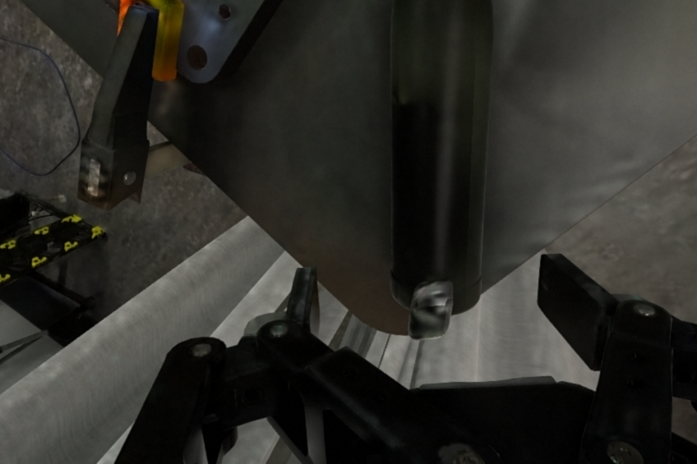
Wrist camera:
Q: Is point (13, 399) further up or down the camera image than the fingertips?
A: Down
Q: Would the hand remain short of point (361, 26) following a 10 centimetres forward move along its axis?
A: No
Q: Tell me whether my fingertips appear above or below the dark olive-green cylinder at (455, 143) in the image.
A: Below
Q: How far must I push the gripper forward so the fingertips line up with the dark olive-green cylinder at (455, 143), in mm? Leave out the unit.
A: 7
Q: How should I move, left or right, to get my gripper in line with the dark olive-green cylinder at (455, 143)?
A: right
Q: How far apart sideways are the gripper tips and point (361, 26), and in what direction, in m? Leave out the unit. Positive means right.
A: -0.020
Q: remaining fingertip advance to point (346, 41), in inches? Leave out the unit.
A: 2.3
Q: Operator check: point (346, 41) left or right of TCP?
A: left
